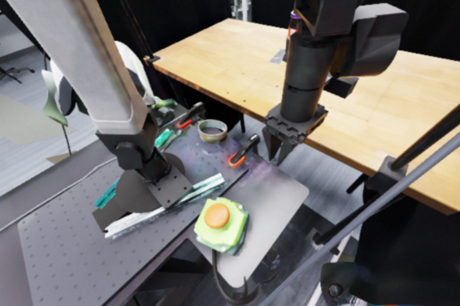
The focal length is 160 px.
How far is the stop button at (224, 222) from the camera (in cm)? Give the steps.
Actual size ≈ 8.9 cm
Endpoints: (213, 248), (235, 201)
Size in the image = sqrt((235 - 213)^2 + (248 - 201)^2) = 52 px
Depth = focal length * actual size / size in the image = 160 * 8.9 / 52 = 27.4 cm
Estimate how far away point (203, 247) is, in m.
0.323
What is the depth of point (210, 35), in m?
0.878
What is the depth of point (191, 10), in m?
0.885
